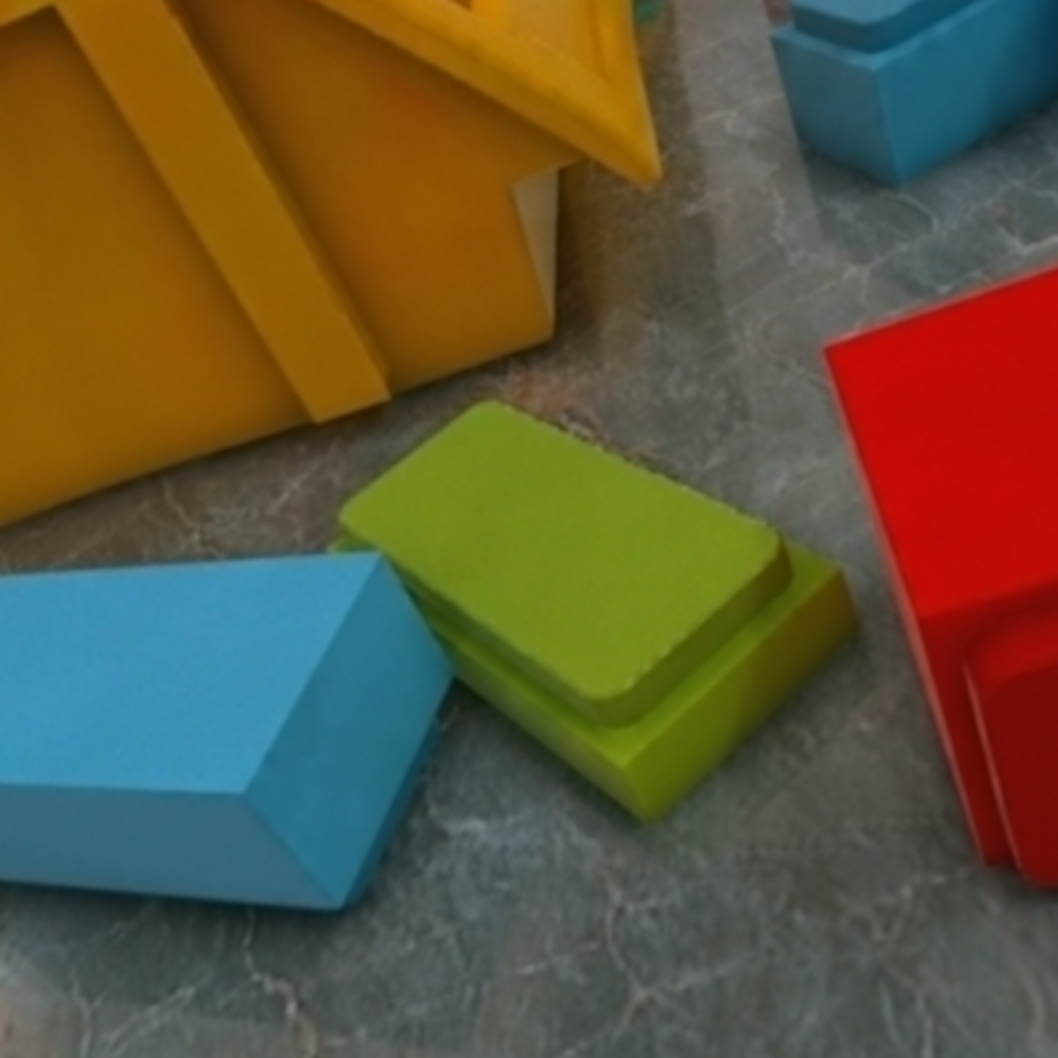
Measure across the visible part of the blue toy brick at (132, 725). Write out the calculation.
Physical size ≈ 3.7 cm
Edge pixels: (117, 890), (147, 567)
Apparent size = √((147 - 117)² + (890 - 567)²) = 324 px
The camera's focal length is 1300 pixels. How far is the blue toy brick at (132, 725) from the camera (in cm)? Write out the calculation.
Distance = focal length · physical size / apparent size = 1300 · 3.7 / 324 = 14.8 cm
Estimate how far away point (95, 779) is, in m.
0.125
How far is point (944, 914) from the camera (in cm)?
11.0
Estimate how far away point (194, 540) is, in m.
0.202
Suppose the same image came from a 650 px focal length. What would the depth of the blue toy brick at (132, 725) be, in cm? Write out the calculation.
Distance = focal length · physical size / apparent size = 650 · 3.7 / 324 = 7.4 cm
